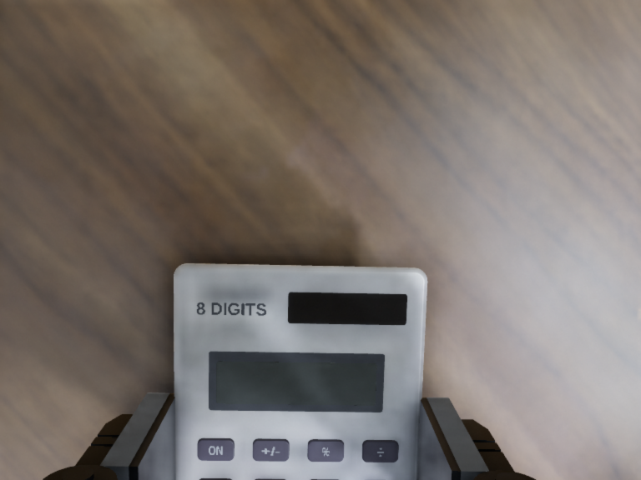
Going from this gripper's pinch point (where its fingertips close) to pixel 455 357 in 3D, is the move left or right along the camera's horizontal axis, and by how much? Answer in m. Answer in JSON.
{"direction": "right", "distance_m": 0.039}

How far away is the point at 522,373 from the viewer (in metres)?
0.17

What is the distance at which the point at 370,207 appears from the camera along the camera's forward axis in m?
0.16

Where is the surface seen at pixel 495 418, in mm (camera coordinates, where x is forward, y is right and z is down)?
(171, 45, 46)

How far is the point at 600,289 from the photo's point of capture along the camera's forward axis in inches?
6.54

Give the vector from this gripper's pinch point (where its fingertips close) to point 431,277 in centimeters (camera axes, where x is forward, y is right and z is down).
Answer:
(1.6, 3.3, -3.6)

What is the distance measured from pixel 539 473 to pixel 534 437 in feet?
0.03

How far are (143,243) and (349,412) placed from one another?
64 millimetres

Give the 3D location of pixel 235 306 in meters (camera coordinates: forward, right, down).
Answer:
(0.142, -0.018, 0.014)

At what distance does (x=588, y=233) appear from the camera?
164 millimetres

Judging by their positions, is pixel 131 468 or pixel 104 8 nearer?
pixel 131 468

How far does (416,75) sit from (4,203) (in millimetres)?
104

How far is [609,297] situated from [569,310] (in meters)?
0.01

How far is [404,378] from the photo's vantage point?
0.14 m

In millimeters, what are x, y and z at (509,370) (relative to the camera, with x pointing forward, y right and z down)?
(169, 48, 33)

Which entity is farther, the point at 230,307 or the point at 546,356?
the point at 546,356

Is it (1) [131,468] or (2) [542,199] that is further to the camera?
(2) [542,199]

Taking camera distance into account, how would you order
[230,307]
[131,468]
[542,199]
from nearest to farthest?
[131,468] < [230,307] < [542,199]

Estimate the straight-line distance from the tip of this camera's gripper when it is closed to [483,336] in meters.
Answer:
0.05

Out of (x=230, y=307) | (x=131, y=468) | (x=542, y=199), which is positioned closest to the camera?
(x=131, y=468)

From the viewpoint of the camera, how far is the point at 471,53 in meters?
0.16

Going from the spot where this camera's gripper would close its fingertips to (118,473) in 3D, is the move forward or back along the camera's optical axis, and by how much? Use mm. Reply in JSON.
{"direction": "back", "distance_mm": 35}

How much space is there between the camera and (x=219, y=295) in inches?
5.55

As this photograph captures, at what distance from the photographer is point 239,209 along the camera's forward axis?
161mm

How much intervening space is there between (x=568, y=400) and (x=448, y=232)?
5.4 cm

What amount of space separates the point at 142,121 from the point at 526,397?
118 mm

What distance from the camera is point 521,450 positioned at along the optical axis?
0.565ft
